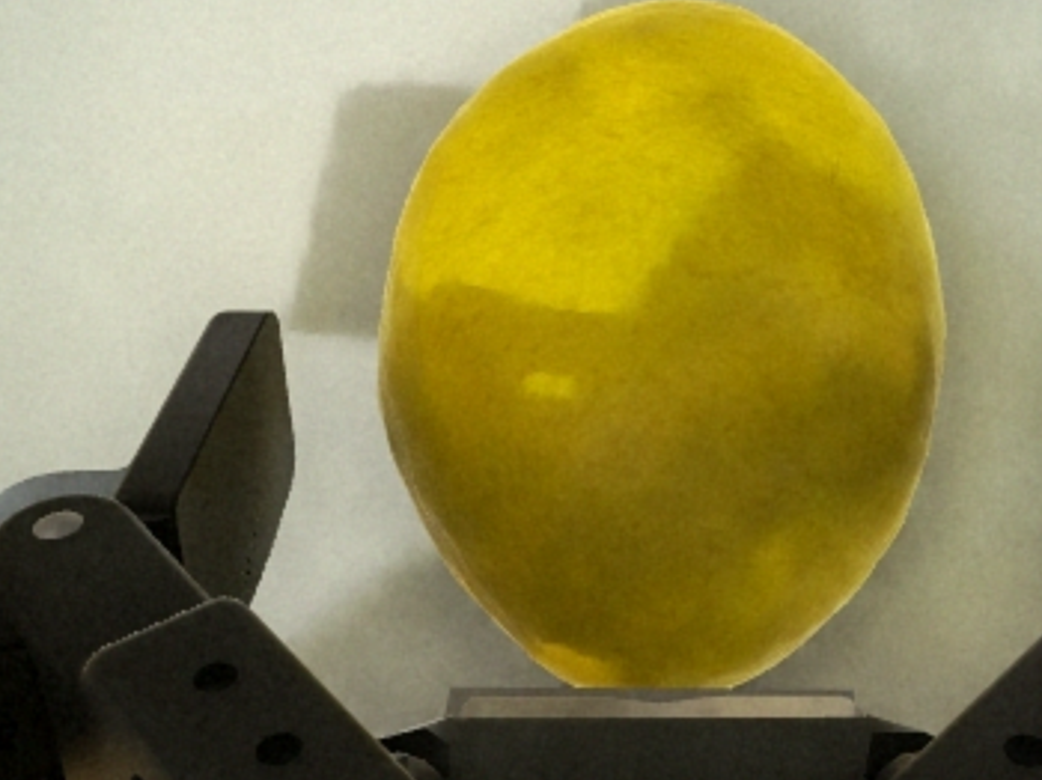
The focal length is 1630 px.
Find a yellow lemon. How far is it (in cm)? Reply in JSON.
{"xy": [596, 299], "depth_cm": 16.1}
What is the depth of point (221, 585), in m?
0.155
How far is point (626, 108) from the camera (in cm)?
17.0
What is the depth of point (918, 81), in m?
0.232
